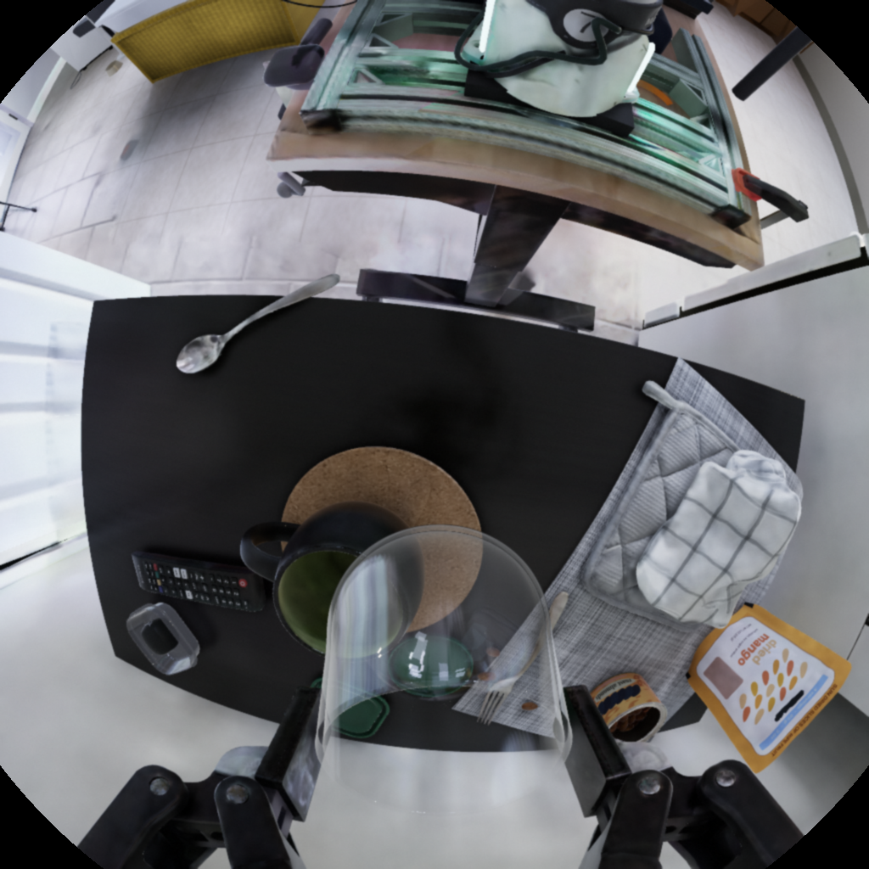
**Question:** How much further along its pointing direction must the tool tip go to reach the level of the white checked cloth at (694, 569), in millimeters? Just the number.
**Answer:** 173

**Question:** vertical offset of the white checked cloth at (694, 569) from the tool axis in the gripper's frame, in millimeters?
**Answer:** 59 down

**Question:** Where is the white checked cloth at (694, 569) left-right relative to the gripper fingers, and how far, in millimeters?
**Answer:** 240 right

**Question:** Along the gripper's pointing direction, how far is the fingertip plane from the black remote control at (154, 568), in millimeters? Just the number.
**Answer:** 202

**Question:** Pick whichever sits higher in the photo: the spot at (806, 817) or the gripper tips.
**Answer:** the gripper tips

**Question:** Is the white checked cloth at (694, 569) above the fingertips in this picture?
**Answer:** yes

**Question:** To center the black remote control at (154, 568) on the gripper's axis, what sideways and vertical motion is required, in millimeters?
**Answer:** 301 left, 79 down

